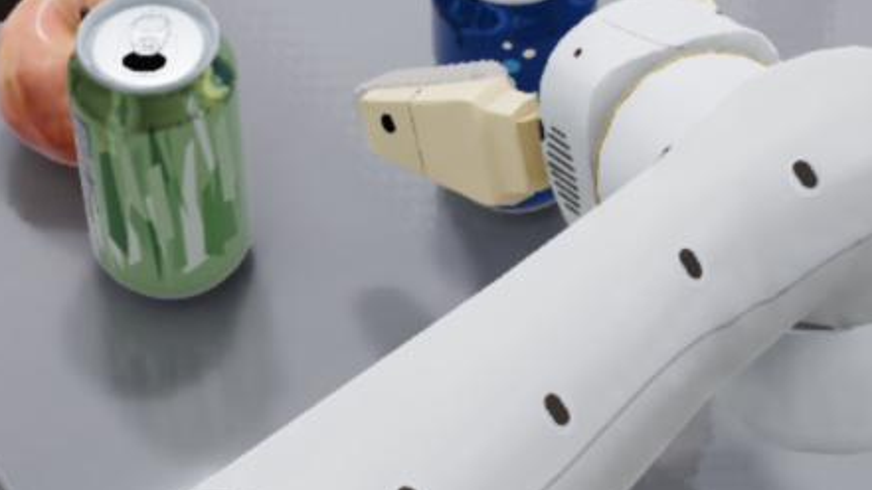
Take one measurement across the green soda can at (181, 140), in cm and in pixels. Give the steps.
Physical size: about 6.5 cm
Endpoints: (77, 155), (245, 131)
Size in pixels = sqrt((245 - 77)^2 + (155 - 131)^2) = 170 px
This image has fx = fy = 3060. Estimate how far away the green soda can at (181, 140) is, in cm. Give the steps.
Depth = focal length * physical size / size in pixels = 3060 * 6.5 / 170 = 117.0 cm
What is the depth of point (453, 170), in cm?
113.8
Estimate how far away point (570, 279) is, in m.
0.845
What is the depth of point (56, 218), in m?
1.263
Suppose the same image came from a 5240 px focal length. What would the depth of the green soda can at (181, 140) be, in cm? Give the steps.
Depth = focal length * physical size / size in pixels = 5240 * 6.5 / 170 = 200.4 cm
